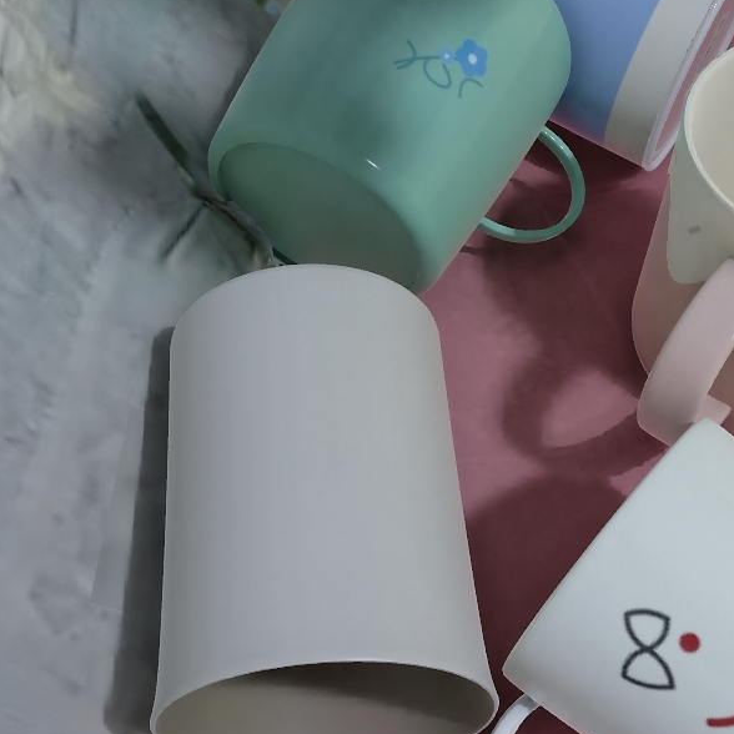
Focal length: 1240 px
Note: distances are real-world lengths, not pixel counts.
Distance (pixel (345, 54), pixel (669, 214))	9.9 centimeters
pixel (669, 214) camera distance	33.0 centimeters
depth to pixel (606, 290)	39.6 centimeters
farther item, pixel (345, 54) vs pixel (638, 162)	Pixel (638, 162)
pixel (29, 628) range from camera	30.4 centimeters
